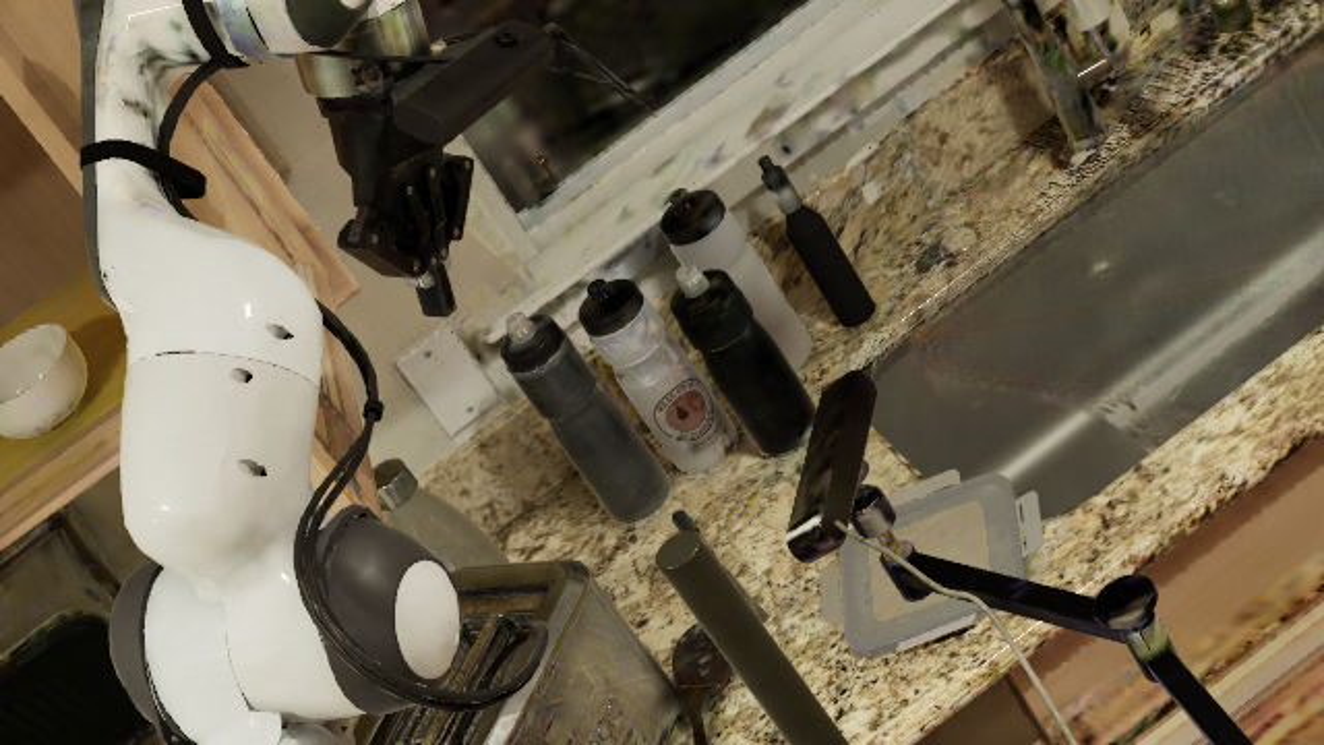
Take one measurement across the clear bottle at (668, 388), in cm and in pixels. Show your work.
Actual span ≈ 7.2 cm
Endpoints: (637, 410), (696, 370)
Span in the image = sqrt((696 - 637)^2 + (410 - 370)^2) = 71 px
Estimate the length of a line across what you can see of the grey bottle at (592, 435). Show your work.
Actual span ≈ 7.0 cm
Endpoints: (566, 455), (624, 414)
Span in the image = sqrt((624 - 566)^2 + (455 - 414)^2) = 71 px
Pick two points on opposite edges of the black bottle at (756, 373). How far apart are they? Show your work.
Actual span ≈ 7.3 cm
Endpoints: (722, 397), (783, 356)
Span in the image = sqrt((783 - 722)^2 + (397 - 356)^2) = 73 px
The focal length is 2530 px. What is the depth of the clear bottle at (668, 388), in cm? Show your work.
Distance from the camera = focal length * actual span / span in the image = 2530 * 7.2 / 71 = 256.6 cm
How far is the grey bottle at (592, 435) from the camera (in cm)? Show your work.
Distance from the camera = focal length * actual span / span in the image = 2530 * 7.0 / 71 = 249.4 cm
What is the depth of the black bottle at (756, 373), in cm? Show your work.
Distance from the camera = focal length * actual span / span in the image = 2530 * 7.3 / 73 = 253.0 cm
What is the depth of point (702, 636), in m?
2.365
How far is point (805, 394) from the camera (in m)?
2.527
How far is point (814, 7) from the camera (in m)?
2.685
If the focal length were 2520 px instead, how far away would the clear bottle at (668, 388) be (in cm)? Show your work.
Distance from the camera = focal length * actual span / span in the image = 2520 * 7.2 / 71 = 255.5 cm
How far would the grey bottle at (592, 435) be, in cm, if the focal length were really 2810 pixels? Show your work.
Distance from the camera = focal length * actual span / span in the image = 2810 * 7.0 / 71 = 277.0 cm
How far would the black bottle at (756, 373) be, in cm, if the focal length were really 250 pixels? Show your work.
Distance from the camera = focal length * actual span / span in the image = 250 * 7.3 / 73 = 25.0 cm
